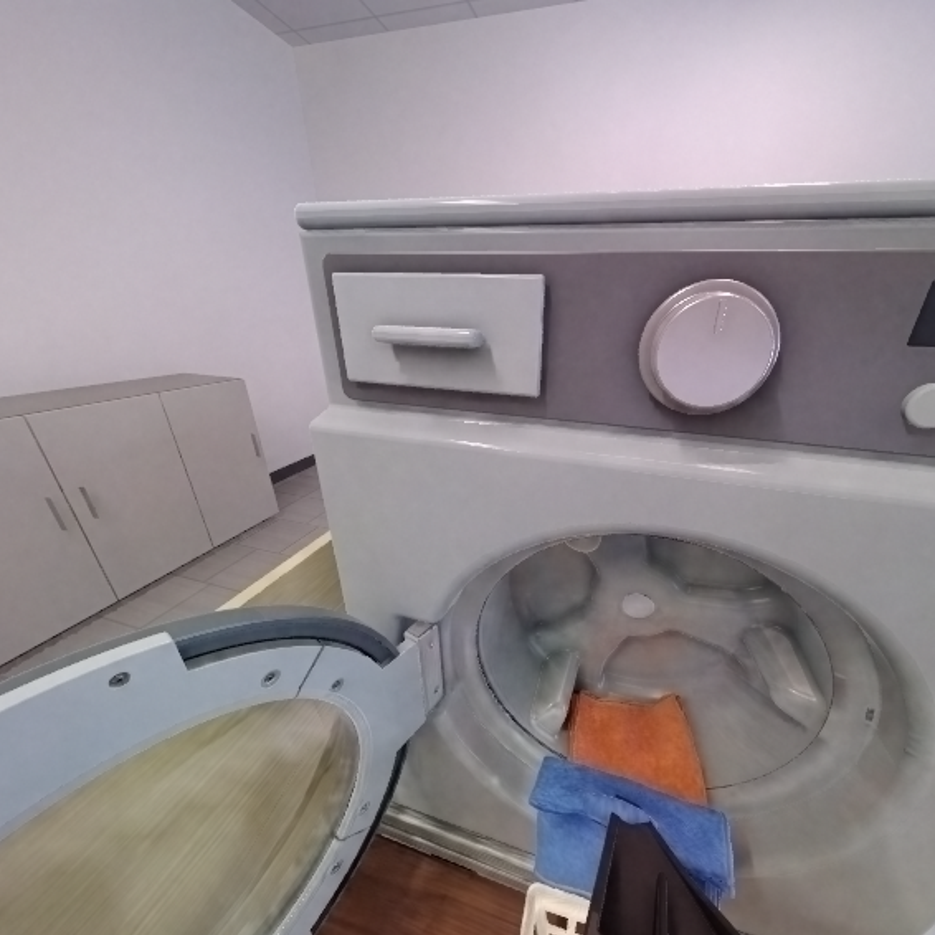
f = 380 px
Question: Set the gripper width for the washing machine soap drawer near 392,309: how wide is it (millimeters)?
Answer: Roughly 48 mm.

